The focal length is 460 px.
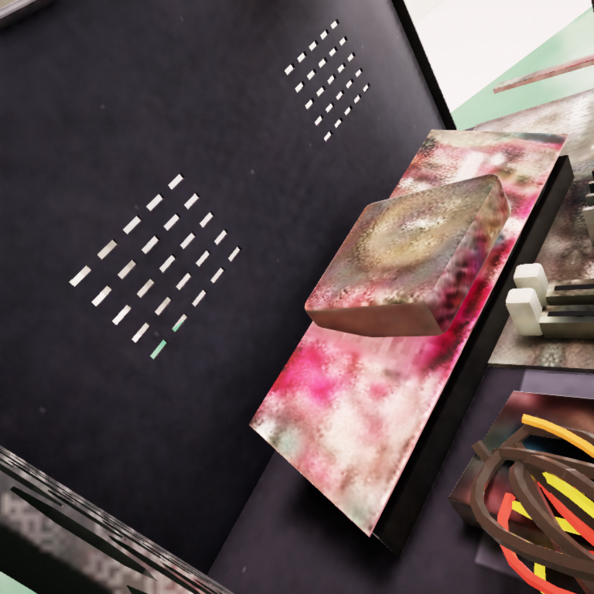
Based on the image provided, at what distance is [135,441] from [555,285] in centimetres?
13.8

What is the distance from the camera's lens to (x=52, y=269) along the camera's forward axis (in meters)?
0.123

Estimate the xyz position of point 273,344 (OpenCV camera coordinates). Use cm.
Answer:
(-0.9, 1.8, 17.7)

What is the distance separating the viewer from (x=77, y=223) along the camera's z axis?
128 mm

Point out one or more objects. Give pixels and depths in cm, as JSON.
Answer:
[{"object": "red expansion card", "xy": [442, 236], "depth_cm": 13.9}]

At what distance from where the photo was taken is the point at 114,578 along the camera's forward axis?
17 mm

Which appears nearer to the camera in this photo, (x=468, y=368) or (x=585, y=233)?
(x=468, y=368)

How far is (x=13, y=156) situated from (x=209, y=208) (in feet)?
0.194

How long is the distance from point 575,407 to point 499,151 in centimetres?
11.5

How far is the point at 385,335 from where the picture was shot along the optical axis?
0.142m

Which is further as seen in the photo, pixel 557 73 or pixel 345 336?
pixel 557 73

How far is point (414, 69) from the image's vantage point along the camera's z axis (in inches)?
10.37

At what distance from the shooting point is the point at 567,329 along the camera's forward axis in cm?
13.7

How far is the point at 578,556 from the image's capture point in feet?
0.262

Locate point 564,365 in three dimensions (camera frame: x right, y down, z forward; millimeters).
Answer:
(77, 20, 134)

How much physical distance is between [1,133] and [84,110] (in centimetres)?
2.3

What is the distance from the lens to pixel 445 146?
19.9 centimetres

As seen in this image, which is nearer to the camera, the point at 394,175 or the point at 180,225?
the point at 180,225
